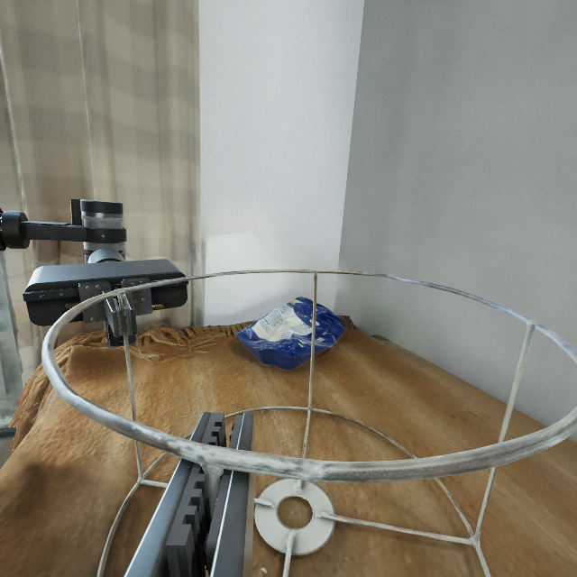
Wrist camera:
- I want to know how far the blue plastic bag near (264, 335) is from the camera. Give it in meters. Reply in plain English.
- That's 0.627 meters.
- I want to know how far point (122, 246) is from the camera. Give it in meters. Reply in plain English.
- That's 0.477 meters.
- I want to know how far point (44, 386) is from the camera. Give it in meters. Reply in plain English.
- That's 0.504 meters.
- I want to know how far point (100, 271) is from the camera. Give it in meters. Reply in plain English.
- That's 0.320 meters.
